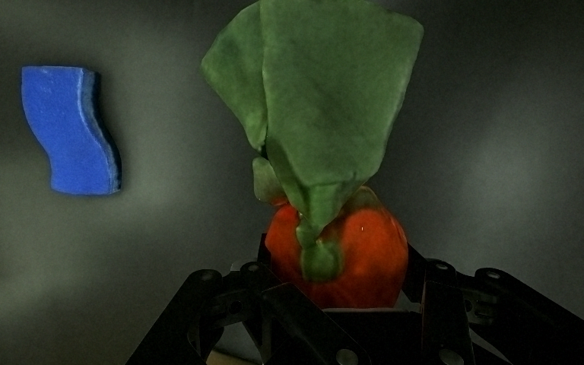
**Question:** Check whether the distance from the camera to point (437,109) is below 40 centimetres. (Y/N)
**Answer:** Y

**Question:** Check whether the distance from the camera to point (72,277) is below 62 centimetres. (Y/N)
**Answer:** Y

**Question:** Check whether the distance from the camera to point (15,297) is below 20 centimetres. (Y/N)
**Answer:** N

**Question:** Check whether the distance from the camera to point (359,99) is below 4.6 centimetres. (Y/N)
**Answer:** N

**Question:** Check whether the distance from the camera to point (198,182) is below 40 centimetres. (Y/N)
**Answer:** Y

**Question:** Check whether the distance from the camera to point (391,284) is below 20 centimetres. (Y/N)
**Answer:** Y

